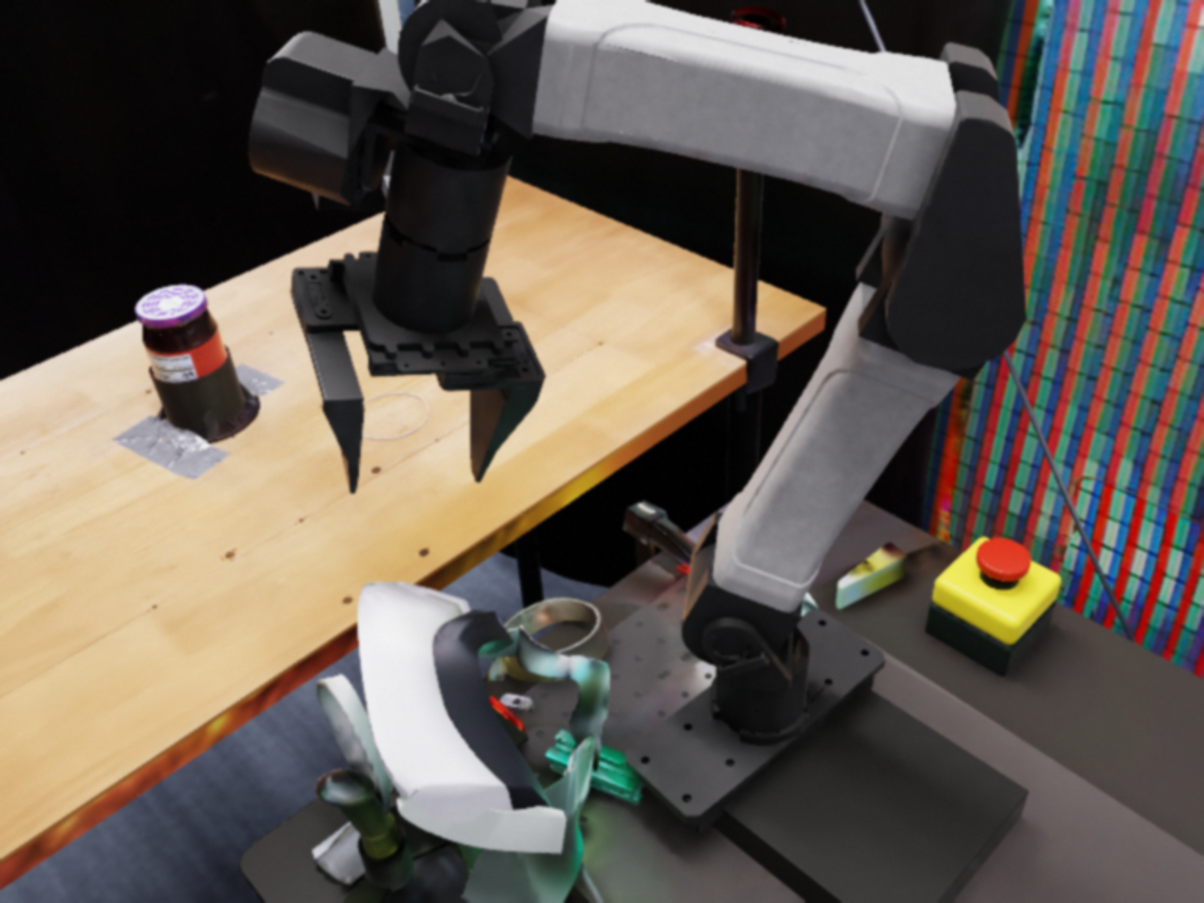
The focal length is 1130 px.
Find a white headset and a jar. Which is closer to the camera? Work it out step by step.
White headset: pixel (425, 681), depth ~ 62.4 cm
Jar: pixel (190, 347), depth ~ 108.8 cm
Comparison: 62.4 < 108.8
Closer: white headset
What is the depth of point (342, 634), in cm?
92.9
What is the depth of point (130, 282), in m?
1.604
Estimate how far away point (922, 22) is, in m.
1.205
